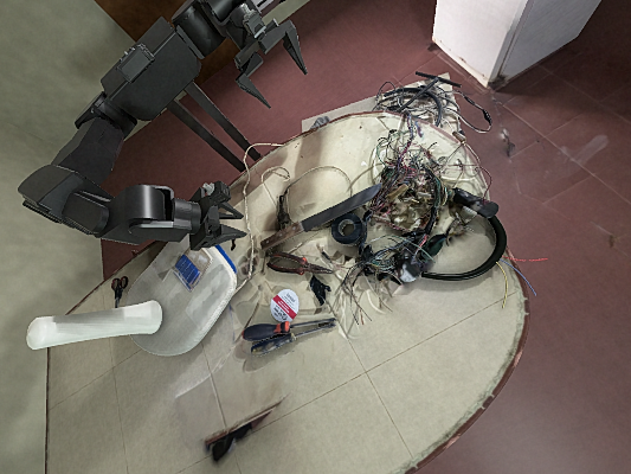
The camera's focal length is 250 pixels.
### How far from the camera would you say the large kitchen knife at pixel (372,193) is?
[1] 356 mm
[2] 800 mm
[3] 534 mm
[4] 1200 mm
3

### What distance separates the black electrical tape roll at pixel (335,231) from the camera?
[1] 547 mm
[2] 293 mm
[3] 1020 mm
1

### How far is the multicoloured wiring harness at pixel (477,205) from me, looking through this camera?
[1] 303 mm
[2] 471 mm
2

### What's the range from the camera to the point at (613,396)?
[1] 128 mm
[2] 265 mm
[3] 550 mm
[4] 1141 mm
4

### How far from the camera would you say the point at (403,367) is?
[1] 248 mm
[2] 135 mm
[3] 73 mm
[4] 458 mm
4

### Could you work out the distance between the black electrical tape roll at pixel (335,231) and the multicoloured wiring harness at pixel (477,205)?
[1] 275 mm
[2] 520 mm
1

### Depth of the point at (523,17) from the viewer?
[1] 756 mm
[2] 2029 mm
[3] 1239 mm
3

